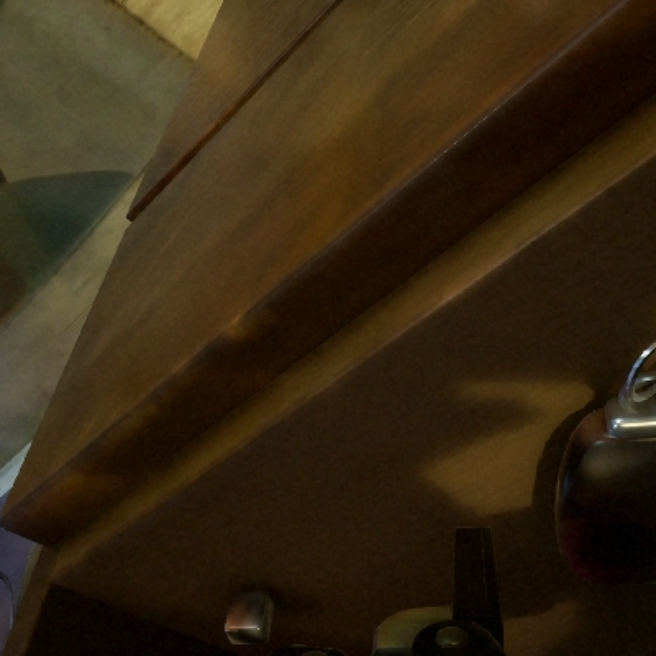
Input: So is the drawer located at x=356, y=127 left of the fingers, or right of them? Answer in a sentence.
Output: Pretty sure it's left.
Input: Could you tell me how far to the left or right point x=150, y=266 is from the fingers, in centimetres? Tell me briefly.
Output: Close to 12.2 cm to the left.
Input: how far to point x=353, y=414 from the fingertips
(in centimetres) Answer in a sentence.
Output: The fingertips are 6.0 cm from point x=353, y=414.
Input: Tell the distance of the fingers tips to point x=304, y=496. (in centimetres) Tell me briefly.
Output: 7.0 cm, roughly.
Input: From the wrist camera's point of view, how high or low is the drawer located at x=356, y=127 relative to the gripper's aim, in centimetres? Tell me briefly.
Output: 8.3 cm up in the wrist view.
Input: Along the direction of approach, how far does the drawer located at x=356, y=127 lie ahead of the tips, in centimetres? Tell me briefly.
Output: About 2.6 cm.
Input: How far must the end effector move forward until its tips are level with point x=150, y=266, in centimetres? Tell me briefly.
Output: 8.8 cm ahead.
